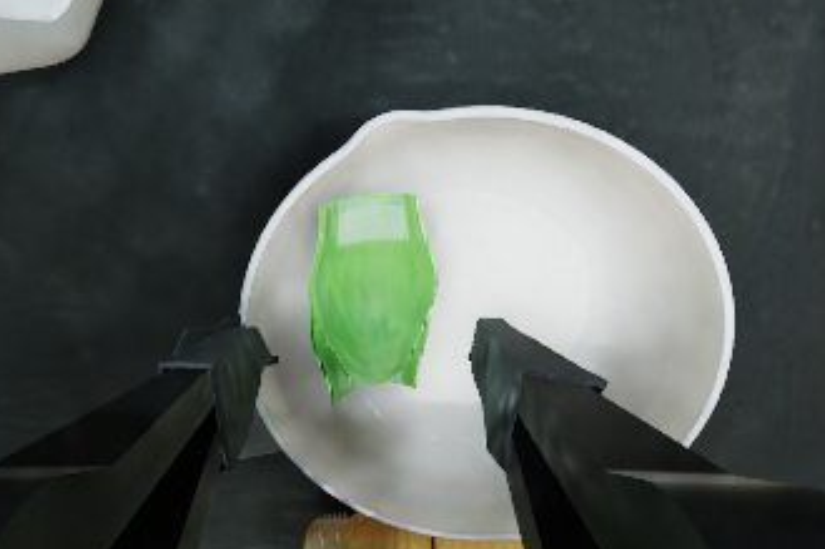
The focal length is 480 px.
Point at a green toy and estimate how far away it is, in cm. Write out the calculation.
Position in the image: (367, 317)
Endpoints: (309, 289), (435, 289)
Apparent size = 435 − 309 = 126 px
Actual size ≈ 3.5 cm
Distance = focal length × actual size ÷ apparent size = 480 × 3.5 ÷ 126 = 13.3 cm
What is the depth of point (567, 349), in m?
0.14
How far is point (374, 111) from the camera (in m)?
0.13
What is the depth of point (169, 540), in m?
0.08
